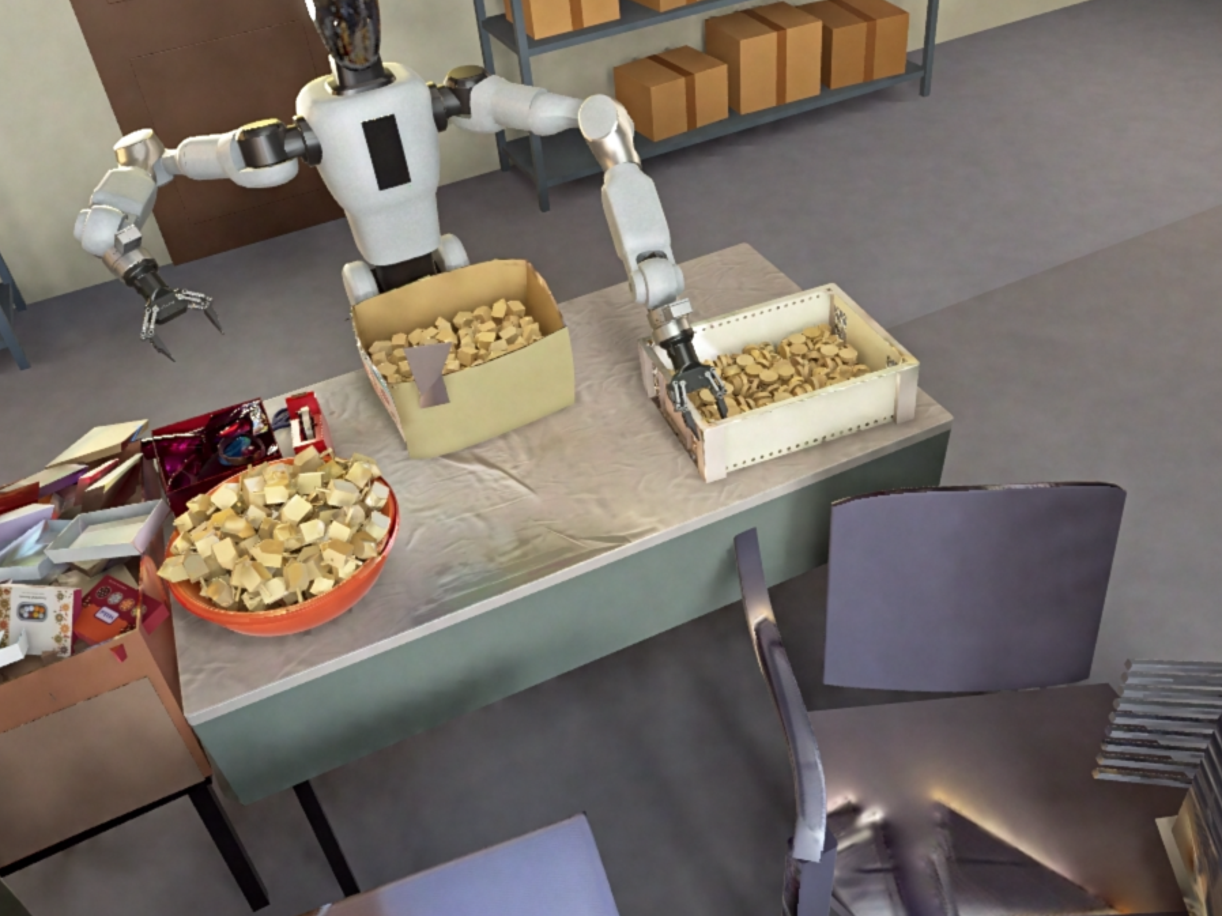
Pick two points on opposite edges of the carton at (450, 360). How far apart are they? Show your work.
True size ≈ 41.1 cm
Endpoints: (375, 389), (563, 317)
Size in pixels = sqrt((563 - 375)^2 + (389 - 317)^2) = 201 px
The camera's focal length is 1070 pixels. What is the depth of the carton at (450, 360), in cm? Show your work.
Depth = focal length * true size / size in pixels = 1070 * 41.1 / 201 = 218.8 cm
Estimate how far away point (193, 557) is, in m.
1.75
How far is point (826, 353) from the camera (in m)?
2.22
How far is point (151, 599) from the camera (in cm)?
177.2
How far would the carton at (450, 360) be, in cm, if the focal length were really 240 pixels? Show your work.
Depth = focal length * true size / size in pixels = 240 * 41.1 / 201 = 49.1 cm
